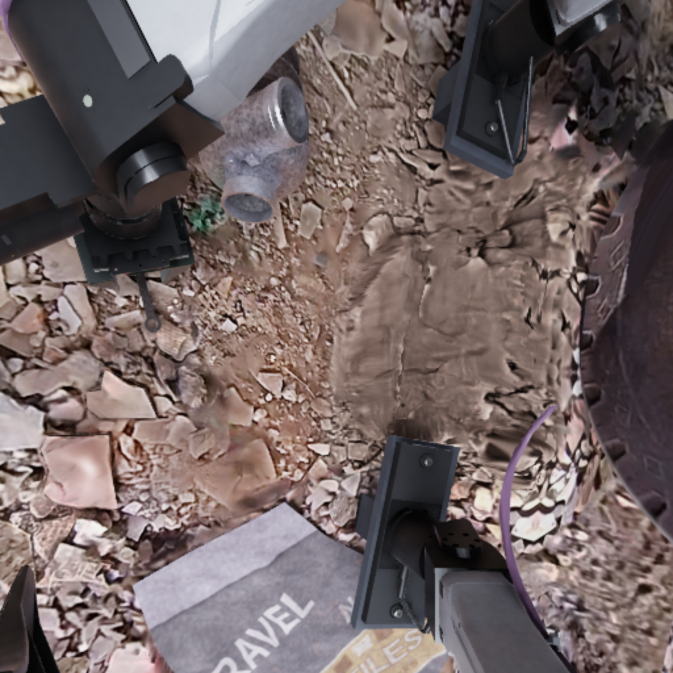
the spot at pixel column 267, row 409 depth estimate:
51 cm.
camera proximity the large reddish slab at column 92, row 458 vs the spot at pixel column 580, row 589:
The large reddish slab at column 92, row 458.
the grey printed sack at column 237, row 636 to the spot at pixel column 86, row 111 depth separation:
26 cm.
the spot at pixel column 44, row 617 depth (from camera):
37 cm.
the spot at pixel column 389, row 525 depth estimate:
45 cm.
